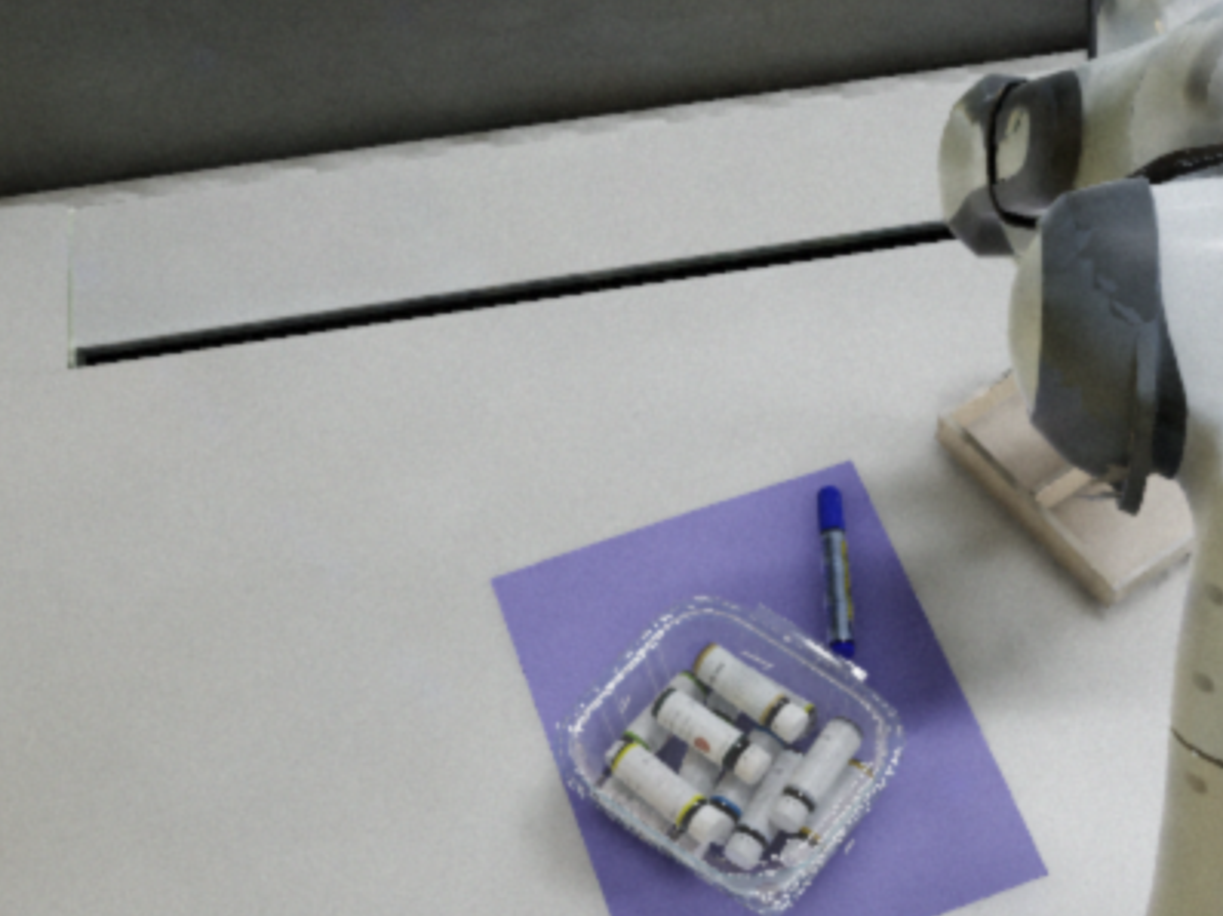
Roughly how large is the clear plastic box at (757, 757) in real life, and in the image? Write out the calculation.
Actual size: about 18.5 cm
Edges: (614, 656), (853, 826)
Size in pixels = sqrt((853 - 614)^2 + (826 - 656)^2) = 293 px
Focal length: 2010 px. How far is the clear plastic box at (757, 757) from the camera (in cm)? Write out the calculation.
Depth = focal length * actual size / size in pixels = 2010 * 18.5 / 293 = 126.9 cm
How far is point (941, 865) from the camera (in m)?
1.23
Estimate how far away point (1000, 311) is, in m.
1.47
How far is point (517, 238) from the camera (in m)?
1.51
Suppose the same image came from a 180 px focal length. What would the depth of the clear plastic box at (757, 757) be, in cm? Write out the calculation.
Depth = focal length * actual size / size in pixels = 180 * 18.5 / 293 = 11.4 cm
